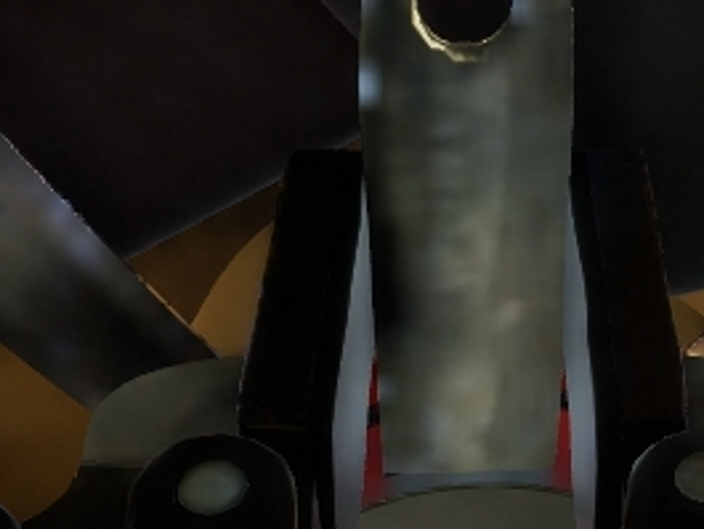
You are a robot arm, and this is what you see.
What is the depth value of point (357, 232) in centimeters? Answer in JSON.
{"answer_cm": 15.6}
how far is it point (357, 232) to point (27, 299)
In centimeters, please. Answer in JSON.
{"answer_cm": 4.7}
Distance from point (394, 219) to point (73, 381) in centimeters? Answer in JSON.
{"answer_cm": 4.7}
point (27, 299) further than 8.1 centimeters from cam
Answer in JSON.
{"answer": true}
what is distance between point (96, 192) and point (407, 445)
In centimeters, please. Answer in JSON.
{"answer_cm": 4.6}
